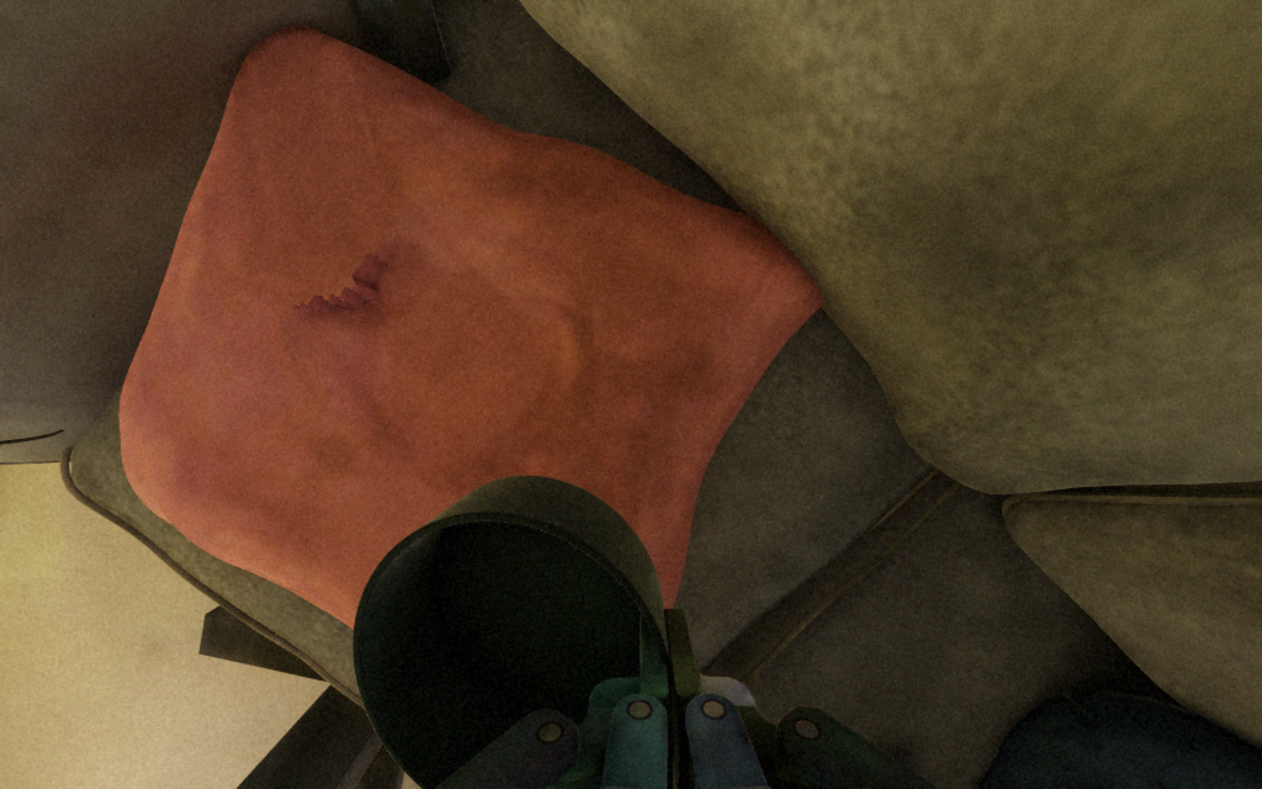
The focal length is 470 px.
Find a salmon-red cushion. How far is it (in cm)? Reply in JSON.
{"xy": [412, 248], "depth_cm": 28.2}
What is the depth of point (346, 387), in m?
0.288
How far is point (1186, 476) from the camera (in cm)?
24.7
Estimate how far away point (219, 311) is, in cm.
26.9
